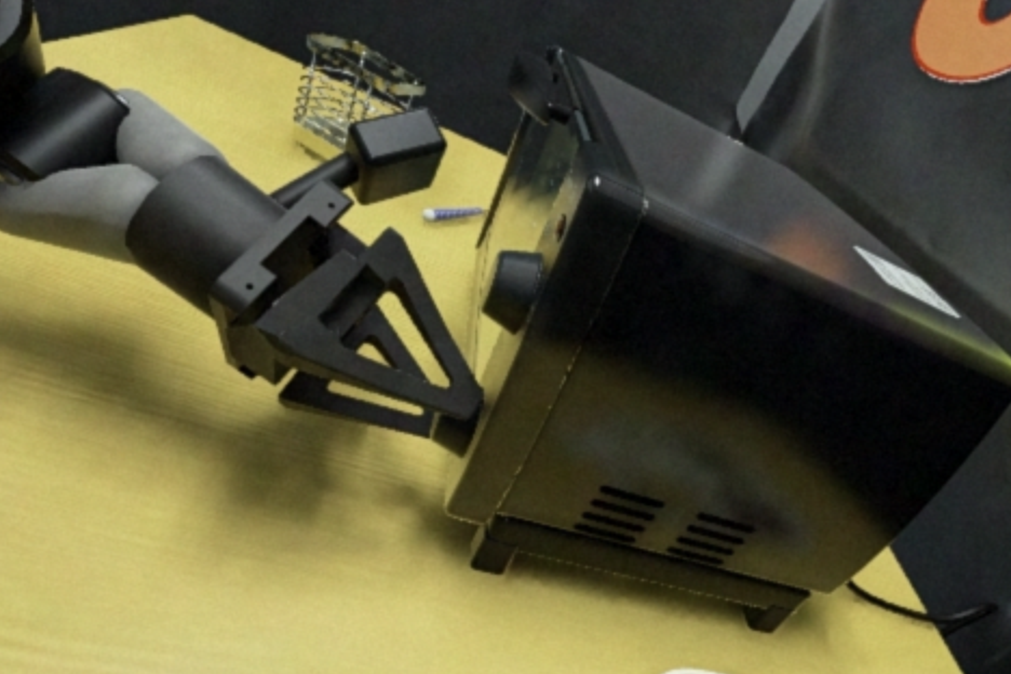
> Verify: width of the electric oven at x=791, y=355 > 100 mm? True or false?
true
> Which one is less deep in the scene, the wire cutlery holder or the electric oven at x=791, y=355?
the electric oven
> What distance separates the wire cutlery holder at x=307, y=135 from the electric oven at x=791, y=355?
about 578 mm
